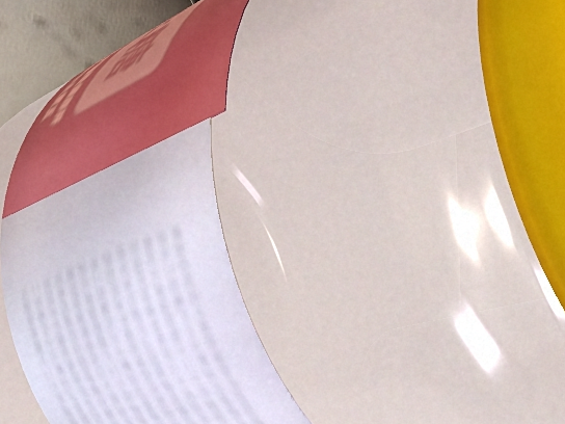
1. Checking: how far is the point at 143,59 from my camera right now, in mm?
Approx. 231mm
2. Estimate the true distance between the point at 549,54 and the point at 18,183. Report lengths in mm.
Approx. 137mm
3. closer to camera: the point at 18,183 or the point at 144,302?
The point at 144,302
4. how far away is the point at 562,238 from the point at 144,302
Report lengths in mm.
Approx. 87mm
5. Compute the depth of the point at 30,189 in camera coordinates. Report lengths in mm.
Approx. 241mm
